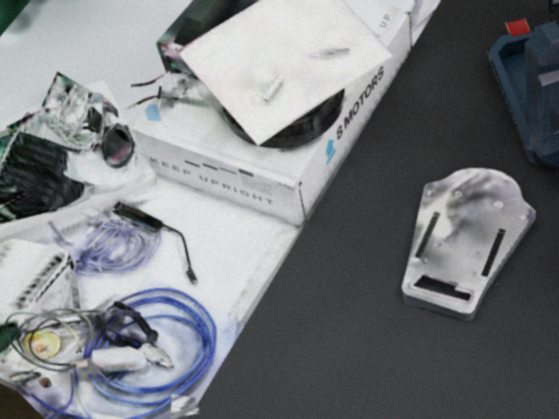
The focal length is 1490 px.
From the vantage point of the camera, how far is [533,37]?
225.8 cm

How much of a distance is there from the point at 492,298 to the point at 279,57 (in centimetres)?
53.2

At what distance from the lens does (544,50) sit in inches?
87.97

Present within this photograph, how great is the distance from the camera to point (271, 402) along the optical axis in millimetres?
2305

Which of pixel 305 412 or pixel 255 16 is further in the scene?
pixel 255 16

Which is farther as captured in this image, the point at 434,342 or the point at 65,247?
the point at 65,247

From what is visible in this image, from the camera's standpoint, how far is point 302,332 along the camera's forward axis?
2371 millimetres

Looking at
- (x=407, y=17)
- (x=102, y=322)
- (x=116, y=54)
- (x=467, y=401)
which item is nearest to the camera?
(x=467, y=401)

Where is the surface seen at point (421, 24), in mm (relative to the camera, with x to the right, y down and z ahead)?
(263, -342, 2757)

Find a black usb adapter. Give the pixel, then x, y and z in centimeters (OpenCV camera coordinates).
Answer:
[141,215], at (-23.8, 1.1, 256.4)

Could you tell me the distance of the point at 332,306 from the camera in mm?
2391

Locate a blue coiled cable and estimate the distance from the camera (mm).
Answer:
(180, 388), 2356 mm

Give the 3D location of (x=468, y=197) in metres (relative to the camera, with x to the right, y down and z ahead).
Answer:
(0.310, -0.020, 2.453)

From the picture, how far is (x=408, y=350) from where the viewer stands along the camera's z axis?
2.33 m

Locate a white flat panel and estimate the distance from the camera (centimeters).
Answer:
(318, 53), 249.5 centimeters

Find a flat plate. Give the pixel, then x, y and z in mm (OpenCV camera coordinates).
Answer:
(466, 227), at (303, 29, 2419)

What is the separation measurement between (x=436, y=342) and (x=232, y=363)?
0.32m

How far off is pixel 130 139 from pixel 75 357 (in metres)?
0.42

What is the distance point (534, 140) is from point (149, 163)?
26.49 inches

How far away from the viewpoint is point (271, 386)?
232.1 centimetres

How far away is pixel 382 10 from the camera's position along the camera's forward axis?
2.64 metres
